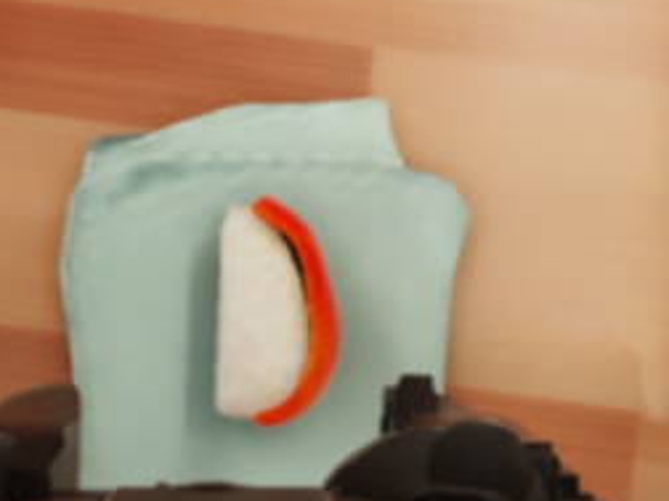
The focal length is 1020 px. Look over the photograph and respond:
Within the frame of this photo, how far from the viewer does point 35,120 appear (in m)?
0.27

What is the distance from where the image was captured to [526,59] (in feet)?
0.93

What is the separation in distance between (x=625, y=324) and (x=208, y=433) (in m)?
0.12

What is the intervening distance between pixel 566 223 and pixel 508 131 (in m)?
0.03

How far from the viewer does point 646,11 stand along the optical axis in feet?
0.94

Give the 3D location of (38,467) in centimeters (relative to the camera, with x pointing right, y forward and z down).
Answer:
(-3.9, 13.4, 2.9)

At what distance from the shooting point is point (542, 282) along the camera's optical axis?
0.932 feet

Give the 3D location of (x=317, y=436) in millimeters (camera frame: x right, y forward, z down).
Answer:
(-5, 273, 49)

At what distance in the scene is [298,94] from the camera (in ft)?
0.91

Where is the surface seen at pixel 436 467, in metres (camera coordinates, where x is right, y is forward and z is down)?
(0.012, 0.124, 0.026)

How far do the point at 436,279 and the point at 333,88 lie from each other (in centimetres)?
5.9

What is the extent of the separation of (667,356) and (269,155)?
4.77 inches

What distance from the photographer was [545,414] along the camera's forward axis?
28.4 centimetres

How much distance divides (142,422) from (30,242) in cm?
5.7

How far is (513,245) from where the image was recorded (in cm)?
28.3

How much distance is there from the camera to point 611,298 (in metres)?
0.29

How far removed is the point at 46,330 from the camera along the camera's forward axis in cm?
27.2

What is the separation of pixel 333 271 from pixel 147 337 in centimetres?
5.2
